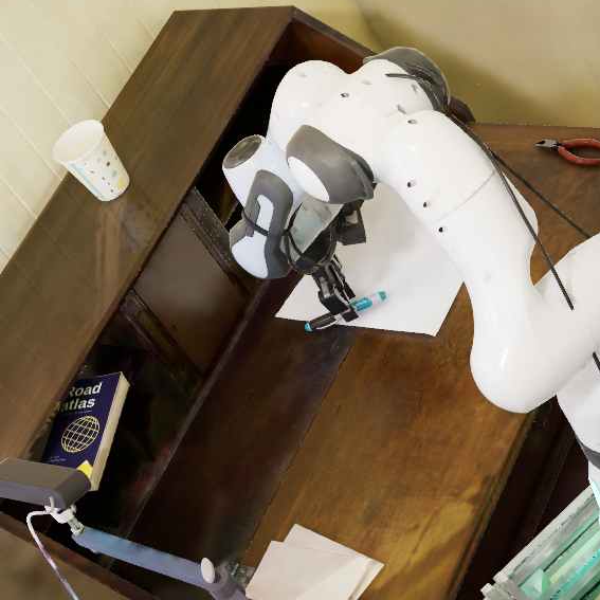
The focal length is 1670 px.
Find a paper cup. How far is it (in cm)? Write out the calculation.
Position in the image: (97, 161)
Opposite edges: (70, 127), (108, 200)
Apparent span = sqrt((108 - 70)^2 + (200 - 127)^2) = 82 px
Actual span: about 13.0 cm
Distance = focal length * actual span / apparent span = 1670 * 13.0 / 82 = 264.8 cm
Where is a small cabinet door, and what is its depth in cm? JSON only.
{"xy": [201, 289], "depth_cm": 264.5}
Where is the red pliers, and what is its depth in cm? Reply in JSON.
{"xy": [574, 159], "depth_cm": 261.7}
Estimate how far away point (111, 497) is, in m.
2.571
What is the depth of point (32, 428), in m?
2.366
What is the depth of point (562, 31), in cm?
321.8
